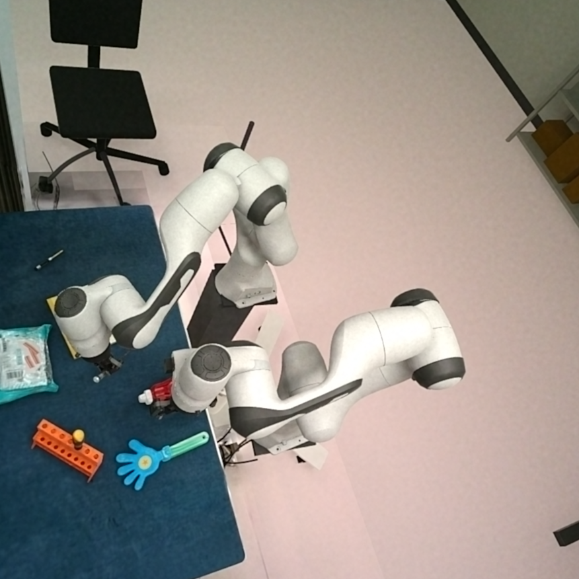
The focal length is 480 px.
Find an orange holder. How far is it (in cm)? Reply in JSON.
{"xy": [55, 447], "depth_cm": 127.2}
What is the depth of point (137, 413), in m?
1.40
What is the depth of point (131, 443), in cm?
133.4
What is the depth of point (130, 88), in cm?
238.6
